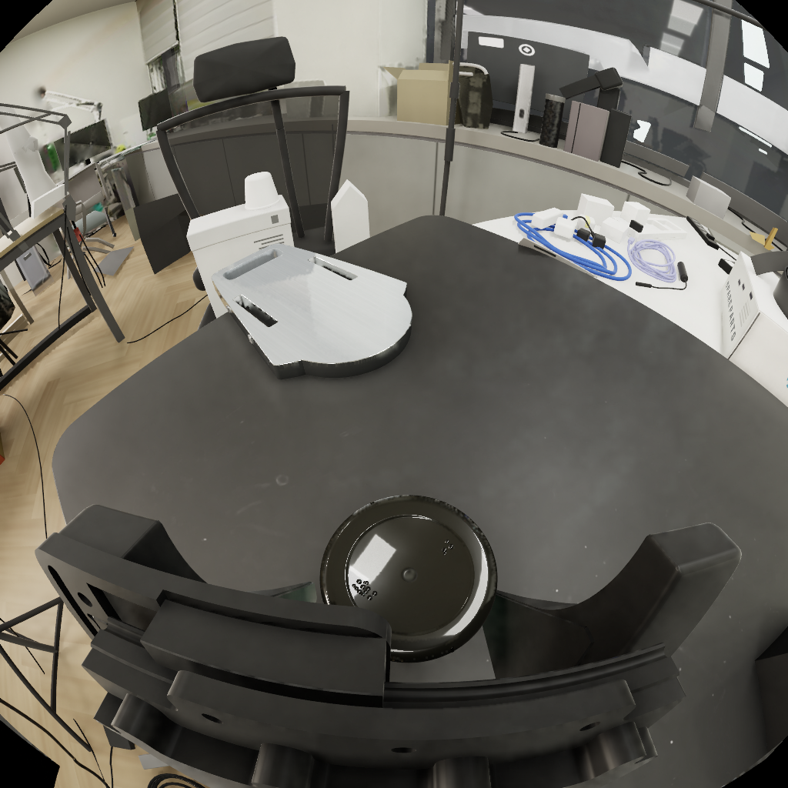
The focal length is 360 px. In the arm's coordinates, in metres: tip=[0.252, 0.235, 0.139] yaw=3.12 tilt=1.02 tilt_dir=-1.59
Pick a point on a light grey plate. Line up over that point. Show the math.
Light grey plate: at (341, 307)
Spot straight below the gripper: (396, 610)
Offset right in the image ≈ -0.069 m
Offset up in the image ≈ 0.279 m
Image right, in the arm's axes = (cos(yaw), sin(yaw)) = (cos(3.12), sin(3.12)) = (-1.000, 0.022)
Image up, in the arm's axes = (-sin(yaw), cos(yaw)) = (-0.022, -1.000)
Move = offset right × image right + offset up × image up = -0.069 × (-1.000, 0.022) + 0.279 × (-0.022, -1.000) = (0.063, -0.281) m
New position = tip + move = (0.252, 0.235) + (0.063, -0.281) = (0.315, -0.046) m
Distance to move = √(0.063² + (-0.281)²) = 0.288 m
Lined up already (within 0.02 m)? 0.288 ≥ 0.02, so no
